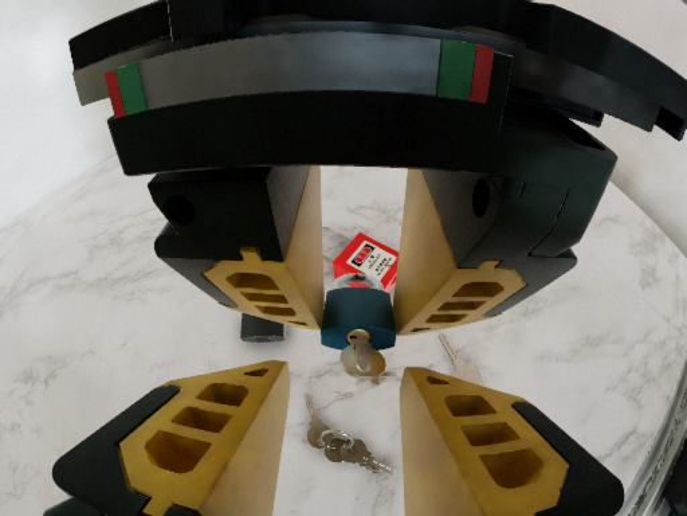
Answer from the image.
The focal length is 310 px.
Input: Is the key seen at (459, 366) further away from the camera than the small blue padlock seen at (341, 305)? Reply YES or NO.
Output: YES
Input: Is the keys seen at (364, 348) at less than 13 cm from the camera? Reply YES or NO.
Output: YES
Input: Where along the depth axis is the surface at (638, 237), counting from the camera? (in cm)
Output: Roughly 28.5 cm.
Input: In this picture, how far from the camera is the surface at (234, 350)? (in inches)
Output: About 8.3 in.
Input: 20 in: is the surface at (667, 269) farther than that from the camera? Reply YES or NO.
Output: NO
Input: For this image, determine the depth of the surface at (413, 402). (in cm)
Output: Maybe 7.3 cm.
